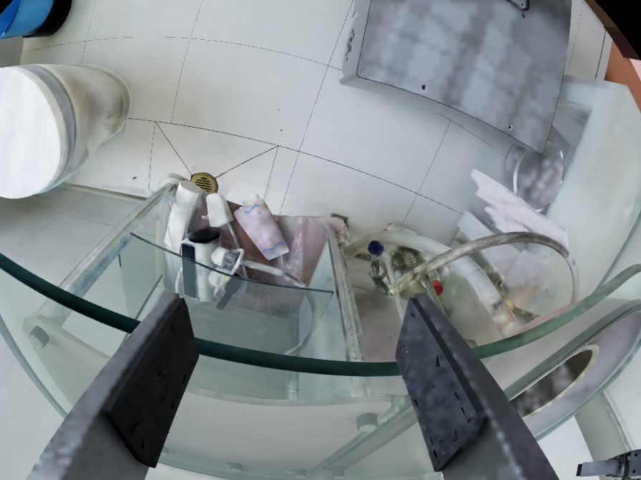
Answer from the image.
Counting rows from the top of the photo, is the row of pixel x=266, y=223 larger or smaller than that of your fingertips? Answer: smaller
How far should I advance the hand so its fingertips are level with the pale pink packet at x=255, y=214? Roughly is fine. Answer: 43 centimeters
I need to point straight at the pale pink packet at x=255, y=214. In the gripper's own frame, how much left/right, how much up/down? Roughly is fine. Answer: 9 centimeters left / 6 centimeters down
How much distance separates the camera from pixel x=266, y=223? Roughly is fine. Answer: 51 centimeters
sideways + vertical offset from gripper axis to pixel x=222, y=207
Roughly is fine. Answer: 15 centimeters left / 5 centimeters down
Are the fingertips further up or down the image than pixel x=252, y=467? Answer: up
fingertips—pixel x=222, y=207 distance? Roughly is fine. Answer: 44 centimeters
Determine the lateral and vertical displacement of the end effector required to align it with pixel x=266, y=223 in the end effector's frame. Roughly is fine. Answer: 7 centimeters left / 8 centimeters down
